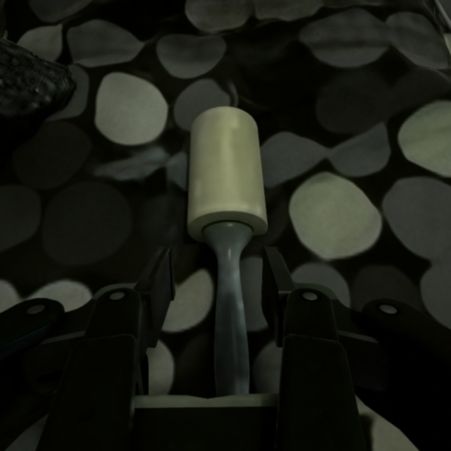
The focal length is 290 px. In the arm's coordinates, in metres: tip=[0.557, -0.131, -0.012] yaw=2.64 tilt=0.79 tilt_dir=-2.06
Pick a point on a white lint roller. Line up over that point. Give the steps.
White lint roller: at (217, 143)
Spot straight below the gripper: (221, 301)
Gap right in the picture ≈ -0.004 m
Gap up in the picture ≈ 0.115 m
Picture right, in the arm's axes = (cos(yaw), sin(yaw)) = (cos(2.64), sin(2.64)) = (-0.877, 0.481)
Picture up, in the arm's axes = (-sin(yaw), cos(yaw)) = (-0.481, -0.877)
Move = gap right · picture right + gap up · picture up = -0.004 · (-0.877, 0.481) + 0.115 · (-0.481, -0.877) = (-0.052, -0.103) m
New position = tip + move = (0.557, -0.131) + (-0.052, -0.103) = (0.505, -0.234) m
Length of the move = √((-0.052)² + (-0.103)²) = 0.115 m
Lined up to begin with (within 0.02 m)? 0.115 ≥ 0.02, so no
